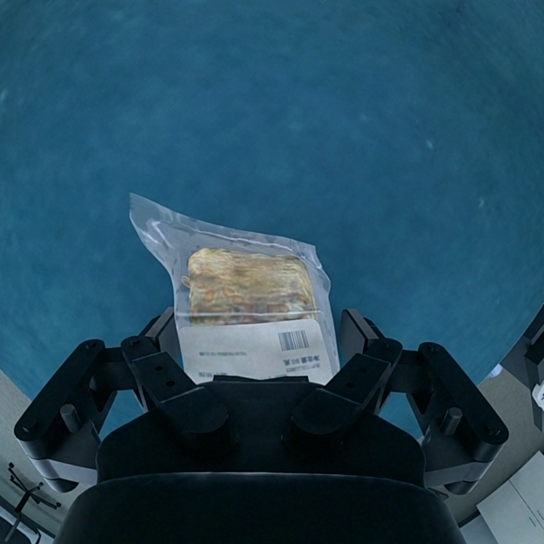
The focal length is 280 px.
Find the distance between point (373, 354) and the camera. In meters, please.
Roughly 0.096 meters from the viewpoint.
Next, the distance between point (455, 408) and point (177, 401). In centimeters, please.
Estimated: 7.6 centimeters.
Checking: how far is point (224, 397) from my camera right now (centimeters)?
I'd estimate 7.4 centimeters.
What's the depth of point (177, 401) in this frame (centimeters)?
It's roughly 5.9 centimeters from the lens.
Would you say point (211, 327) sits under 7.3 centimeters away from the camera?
No
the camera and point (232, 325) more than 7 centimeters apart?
Yes
